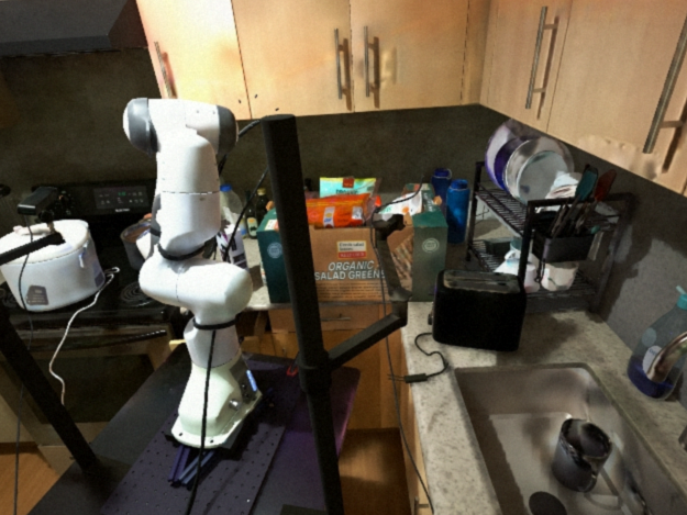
- Distance of the toaster at pixel (485,302) relative to the cutlery box at pixel (563,252) (cm)?
- approximately 24.0 cm
- Distance of the teal spatula at pixel (580,191) relative to the dish rack at pixel (521,270) (cm)?
- approximately 29.0 cm
- Which sits in front relative to the camera, the teal spatula at pixel (580,191) or the dish rack at pixel (521,270)?
- the teal spatula
- Where along the depth axis is the toaster at pixel (485,302), counting from the camera (cm)?
- approximately 103.0 cm
- How far from the camera would you say the cutlery box at pixel (563,252) is (cm)?
- approximately 100.7 cm
- Depth estimate for pixel (287,404), please. Measure in cm.
- approximately 97.8 cm
- what depth is the orange snack bag at pixel (351,208) at
Measure in cm.
- approximately 117.1 cm
